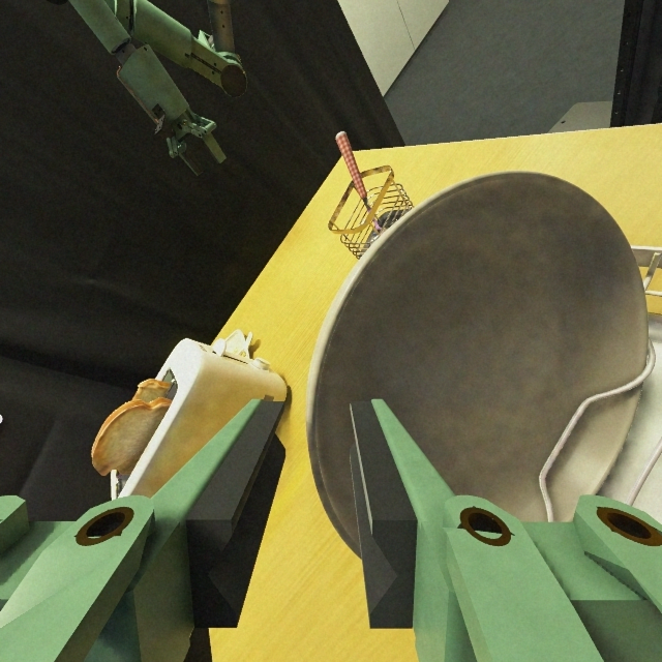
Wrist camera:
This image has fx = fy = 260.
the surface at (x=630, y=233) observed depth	23 centimetres.
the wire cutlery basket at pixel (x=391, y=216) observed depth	43 centimetres.
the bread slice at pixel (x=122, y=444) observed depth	31 centimetres.
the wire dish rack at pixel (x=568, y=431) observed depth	17 centimetres.
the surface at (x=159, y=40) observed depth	50 centimetres.
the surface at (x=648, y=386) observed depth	18 centimetres.
